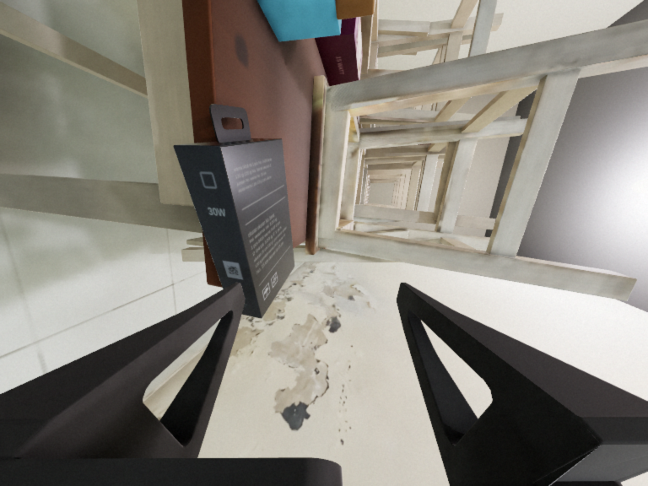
the dark grey box near [234, 222] lateral offset from jaws: 64 mm to the left.
the spot at pixel [431, 264] lateral offset from jaws: 205 mm to the right.
the spot at pixel [318, 111] lateral offset from jaws: 7 mm to the left.
the spot at pixel [244, 138] lateral offset from jaws: 67 mm to the left.
the spot at pixel [431, 264] depth: 375 mm.
fingertip approach offset of the dark grey box near [234, 222]: 51 mm.
the dark grey box near [234, 222] up/down from approach axis (gripper frame): 20 mm up.
